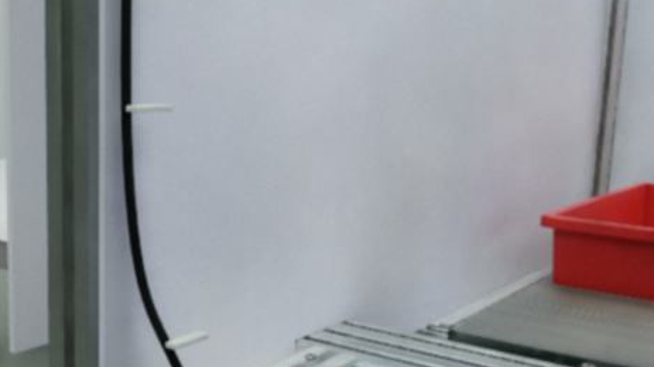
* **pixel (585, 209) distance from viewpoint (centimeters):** 106.9
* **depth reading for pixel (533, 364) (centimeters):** 70.6
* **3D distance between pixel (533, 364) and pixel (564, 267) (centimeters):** 28.8
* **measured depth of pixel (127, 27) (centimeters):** 52.4
